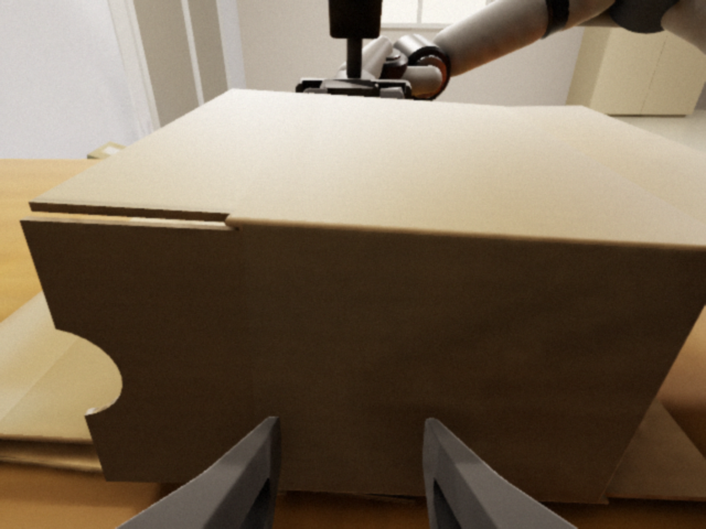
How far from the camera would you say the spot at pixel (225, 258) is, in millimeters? Looks like 105 mm.
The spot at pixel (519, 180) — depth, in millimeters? Maybe 139 mm.
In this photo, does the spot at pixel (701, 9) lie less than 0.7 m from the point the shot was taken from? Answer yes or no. yes
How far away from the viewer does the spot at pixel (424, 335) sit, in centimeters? The depth is 11.6 cm.
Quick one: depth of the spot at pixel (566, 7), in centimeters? The depth is 45.7 cm.
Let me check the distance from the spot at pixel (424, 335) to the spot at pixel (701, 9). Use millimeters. Roughly 548 mm.
